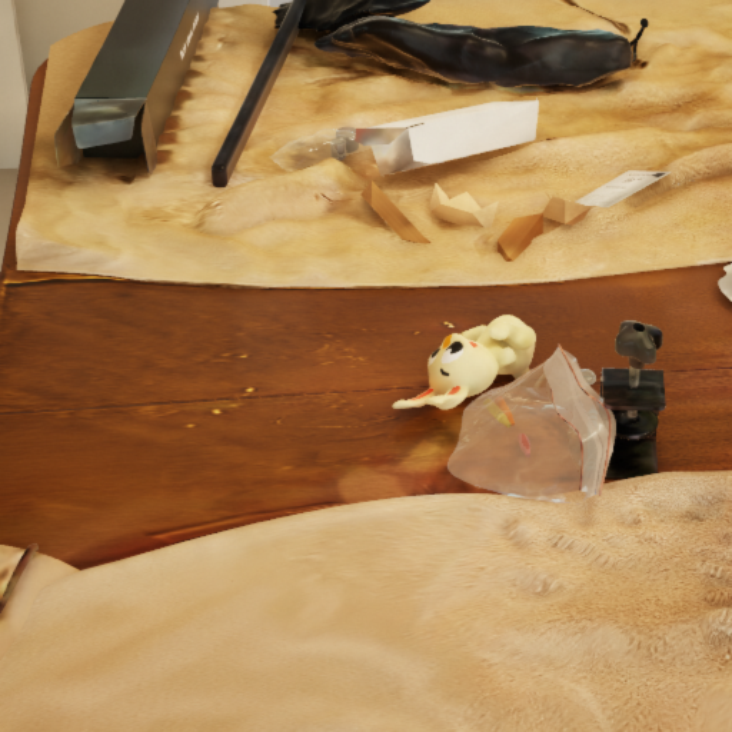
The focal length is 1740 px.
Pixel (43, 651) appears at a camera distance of 1.21 m.
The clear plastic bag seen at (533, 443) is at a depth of 1.34 m.
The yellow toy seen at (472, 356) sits 1.42 m from the camera.
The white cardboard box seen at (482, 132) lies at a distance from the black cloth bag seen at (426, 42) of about 0.18 m.
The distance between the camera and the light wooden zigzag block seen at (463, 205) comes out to 1.65 m.
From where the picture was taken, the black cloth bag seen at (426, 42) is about 1.85 m away.
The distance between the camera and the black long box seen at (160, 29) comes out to 1.88 m.
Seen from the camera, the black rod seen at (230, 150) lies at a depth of 1.75 m.
